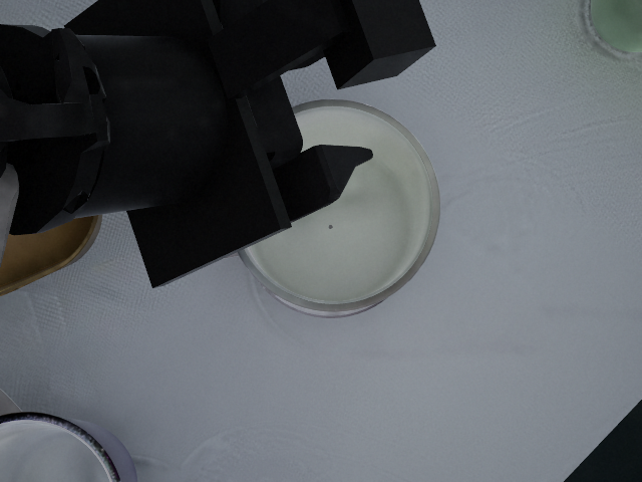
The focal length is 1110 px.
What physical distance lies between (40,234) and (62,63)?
0.237 meters

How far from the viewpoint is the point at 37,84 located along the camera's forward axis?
1.045ft

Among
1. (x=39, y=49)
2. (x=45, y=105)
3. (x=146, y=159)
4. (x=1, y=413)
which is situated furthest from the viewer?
(x=1, y=413)

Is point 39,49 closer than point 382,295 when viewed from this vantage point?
Yes

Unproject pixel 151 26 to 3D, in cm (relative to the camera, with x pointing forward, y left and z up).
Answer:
(37.9, 5.8, 7.3)

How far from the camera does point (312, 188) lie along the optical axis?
38.3 centimetres

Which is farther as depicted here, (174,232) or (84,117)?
(174,232)

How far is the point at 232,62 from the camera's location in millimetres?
340

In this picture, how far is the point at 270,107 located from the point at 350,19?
6.7 cm

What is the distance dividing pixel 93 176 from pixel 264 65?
0.061 metres

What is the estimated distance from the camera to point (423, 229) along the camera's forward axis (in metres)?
0.456

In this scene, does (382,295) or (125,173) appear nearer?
(125,173)

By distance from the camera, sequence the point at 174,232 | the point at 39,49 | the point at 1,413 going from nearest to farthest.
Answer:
the point at 39,49, the point at 174,232, the point at 1,413

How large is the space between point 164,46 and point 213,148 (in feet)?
0.119

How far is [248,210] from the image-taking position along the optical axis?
36.4cm

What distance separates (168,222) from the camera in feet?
1.268

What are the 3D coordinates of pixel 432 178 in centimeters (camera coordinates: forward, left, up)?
(44.3, -4.5, 2.5)

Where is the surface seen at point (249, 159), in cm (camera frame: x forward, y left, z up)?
(36.0, 2.3, 2.7)

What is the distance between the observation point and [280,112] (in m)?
0.378

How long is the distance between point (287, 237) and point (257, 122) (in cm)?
16.1

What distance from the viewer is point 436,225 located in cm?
44.2

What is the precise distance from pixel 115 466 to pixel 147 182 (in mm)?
142

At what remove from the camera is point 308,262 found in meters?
0.522
